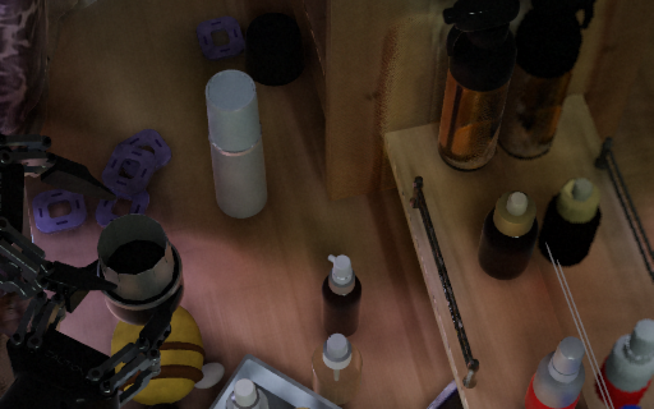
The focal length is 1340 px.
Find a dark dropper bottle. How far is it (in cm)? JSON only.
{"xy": [515, 256], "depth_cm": 104.4}
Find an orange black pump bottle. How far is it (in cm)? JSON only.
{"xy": [486, 41], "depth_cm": 98.4}
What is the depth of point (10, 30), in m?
1.094
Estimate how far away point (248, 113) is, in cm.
108.4
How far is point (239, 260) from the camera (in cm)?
120.5
